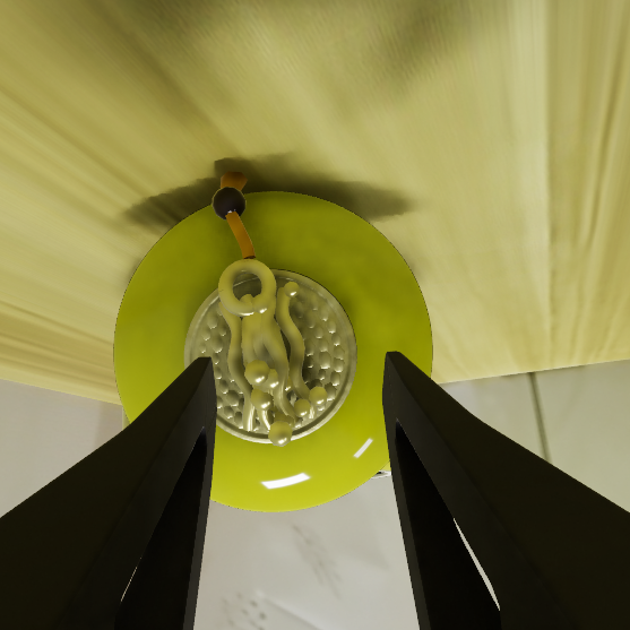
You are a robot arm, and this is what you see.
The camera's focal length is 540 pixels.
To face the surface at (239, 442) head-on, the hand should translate 17 millimetres to the left and 41 millimetres down.
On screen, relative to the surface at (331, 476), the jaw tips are higher.
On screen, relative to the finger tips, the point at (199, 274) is higher.
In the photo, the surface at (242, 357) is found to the left of the gripper.
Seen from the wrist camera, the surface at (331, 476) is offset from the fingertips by 10 millimetres to the right.
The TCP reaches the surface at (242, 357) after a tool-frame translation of 15 millimetres to the left, 17 millimetres down and 26 millimetres forward.
